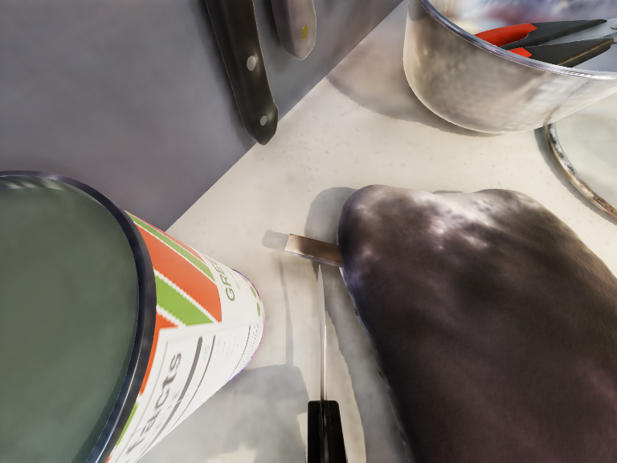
Guess how far the knife at [237, 13] is from the lens.
=> 9.6 cm.
Guess how far point [18, 96] is from the lens.
=> 7.6 cm.
Guess how far point [73, 165] is from the lens.
=> 9.9 cm.
Guess how far point [279, 14] is from the lens.
=> 12.1 cm.
Guess how far point [8, 273] is from the lens.
=> 4.6 cm.
Guess how far point [175, 81] is from the lens.
=> 11.3 cm.
